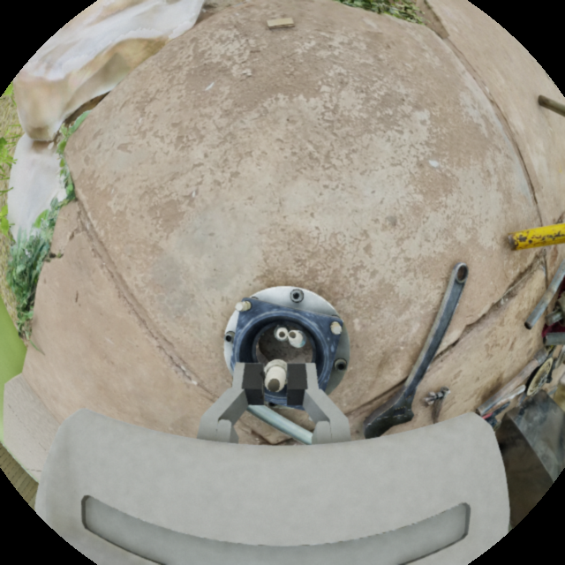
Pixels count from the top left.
Measured left/right from the fingertips, the yellow metal stand at (x=517, y=239) sits 33.9 cm to the right.
The distance separating the adjustable wrench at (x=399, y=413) from the fingertips is 29.4 cm.
The approach-axis offset between the TCP and the yellow metal stand at (x=517, y=239) is 13.1 cm.
